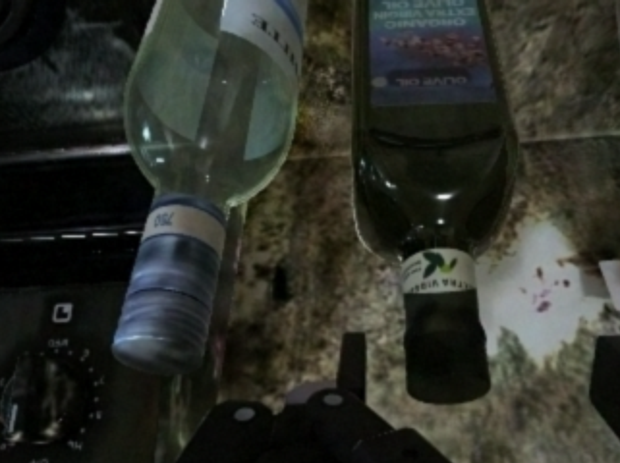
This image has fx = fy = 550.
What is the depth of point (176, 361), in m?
0.185
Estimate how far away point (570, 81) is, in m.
0.449
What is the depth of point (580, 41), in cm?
41.9
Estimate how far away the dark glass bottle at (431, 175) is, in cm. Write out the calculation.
Actual size ≈ 6.9 cm
Opposite edges: (352, 175), (517, 175)
Size in pixels = 517 - 352 = 165 px
Depth = focal length × actual size / size in pixels = 550 × 6.9 / 165 = 23.0 cm
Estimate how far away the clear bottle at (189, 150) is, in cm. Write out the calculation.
Actual size ≈ 6.5 cm
Opposite edges: (129, 144), (285, 160)
Size in pixels = √((285 - 129)² + (160 - 144)²) = 157 px
Depth = focal length × actual size / size in pixels = 550 × 6.5 / 157 = 22.8 cm
